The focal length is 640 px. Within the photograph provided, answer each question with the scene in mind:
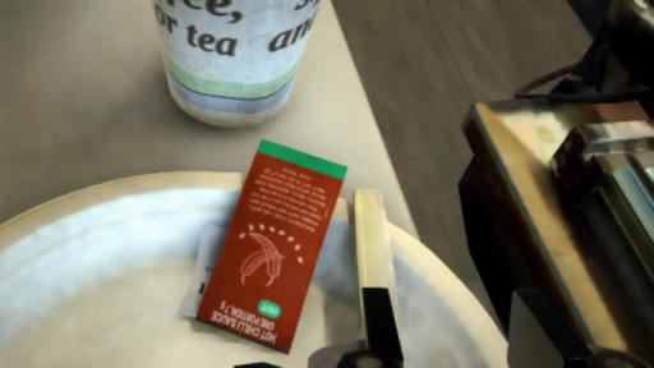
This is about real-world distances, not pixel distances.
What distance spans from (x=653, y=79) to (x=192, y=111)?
0.292m

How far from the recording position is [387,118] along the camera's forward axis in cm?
151.6

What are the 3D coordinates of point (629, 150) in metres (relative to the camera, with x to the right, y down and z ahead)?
(0.185, -0.021, 0.393)

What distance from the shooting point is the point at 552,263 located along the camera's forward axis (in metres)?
0.369

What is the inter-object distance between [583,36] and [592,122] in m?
1.535

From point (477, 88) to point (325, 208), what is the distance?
145.1cm

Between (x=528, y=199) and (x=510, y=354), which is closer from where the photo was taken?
(x=510, y=354)

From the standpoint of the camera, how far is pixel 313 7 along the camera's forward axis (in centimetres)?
25.5

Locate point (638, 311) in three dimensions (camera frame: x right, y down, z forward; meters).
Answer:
(0.172, 0.070, 0.354)

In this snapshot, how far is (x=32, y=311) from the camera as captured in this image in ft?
0.747

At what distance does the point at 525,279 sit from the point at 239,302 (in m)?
0.239

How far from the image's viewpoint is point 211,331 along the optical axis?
0.773 ft

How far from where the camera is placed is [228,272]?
0.238 meters

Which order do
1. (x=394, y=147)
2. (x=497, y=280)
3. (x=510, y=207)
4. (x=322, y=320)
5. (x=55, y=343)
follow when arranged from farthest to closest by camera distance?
(x=394, y=147), (x=497, y=280), (x=510, y=207), (x=322, y=320), (x=55, y=343)

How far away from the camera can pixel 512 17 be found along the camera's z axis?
72.00 inches

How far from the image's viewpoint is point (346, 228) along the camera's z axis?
253 millimetres

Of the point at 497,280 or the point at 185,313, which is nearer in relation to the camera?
the point at 185,313
